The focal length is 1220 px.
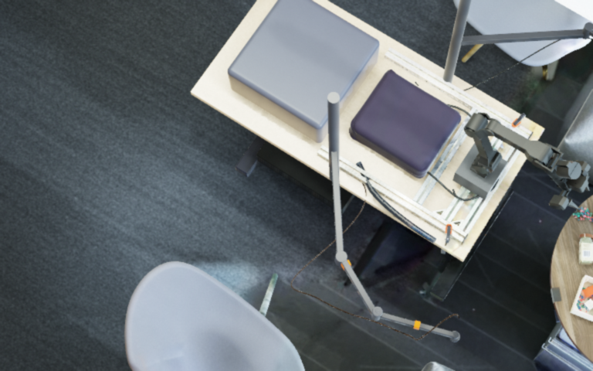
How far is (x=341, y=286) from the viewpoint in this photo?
213.36 inches

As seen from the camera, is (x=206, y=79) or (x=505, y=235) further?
(x=505, y=235)

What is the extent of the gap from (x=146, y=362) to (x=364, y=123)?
3.982 feet

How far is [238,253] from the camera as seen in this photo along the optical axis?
5.478 m

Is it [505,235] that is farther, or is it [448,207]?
[505,235]

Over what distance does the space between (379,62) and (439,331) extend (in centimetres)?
120.2

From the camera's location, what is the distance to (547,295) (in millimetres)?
5377

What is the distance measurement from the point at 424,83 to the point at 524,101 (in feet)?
3.572

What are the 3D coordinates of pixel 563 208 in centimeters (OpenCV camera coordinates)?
(88.4, 7.5, 406.0)

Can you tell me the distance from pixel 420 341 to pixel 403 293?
0.223 meters

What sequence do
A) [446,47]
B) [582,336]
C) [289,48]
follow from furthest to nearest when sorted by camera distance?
[446,47] > [289,48] > [582,336]

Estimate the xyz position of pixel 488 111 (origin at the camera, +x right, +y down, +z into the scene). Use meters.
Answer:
(0.727, -0.279, 4.639)

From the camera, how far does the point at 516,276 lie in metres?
5.406

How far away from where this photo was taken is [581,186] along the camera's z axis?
13.178 ft

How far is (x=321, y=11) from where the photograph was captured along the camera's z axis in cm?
458.4

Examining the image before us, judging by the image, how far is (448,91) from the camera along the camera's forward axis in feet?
15.266

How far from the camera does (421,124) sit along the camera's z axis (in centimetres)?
452.3
